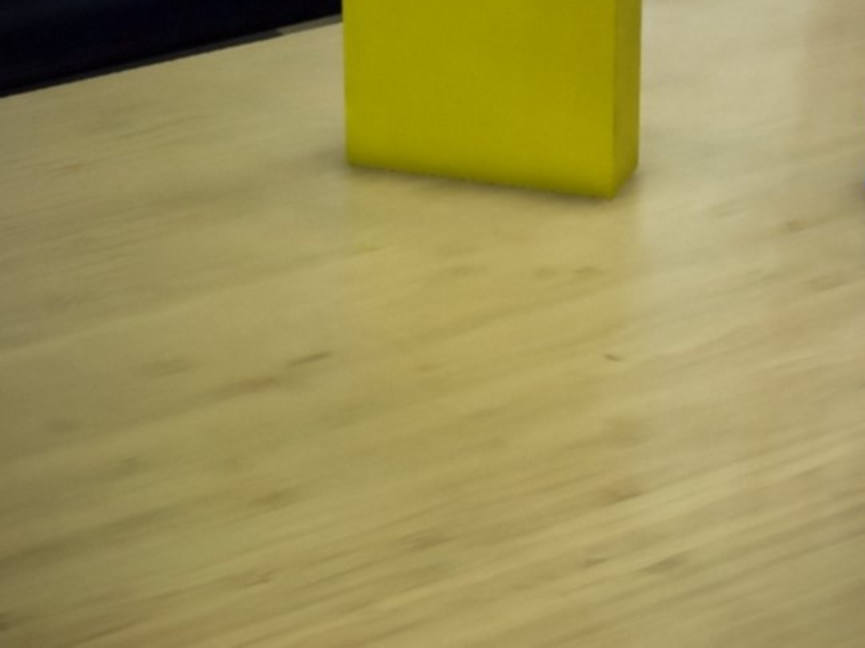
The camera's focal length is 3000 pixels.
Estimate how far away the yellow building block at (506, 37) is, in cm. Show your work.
Actual span ≈ 9.9 cm
Edges: (343, 34), (640, 41)
Span in the image = √((640 − 343)² + (41 − 34)²) = 297 px
Distance from the camera = focal length × actual span / span in the image = 3000 × 9.9 / 297 = 100.0 cm
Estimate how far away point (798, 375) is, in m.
0.88
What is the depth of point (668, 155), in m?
1.03
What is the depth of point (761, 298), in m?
0.93
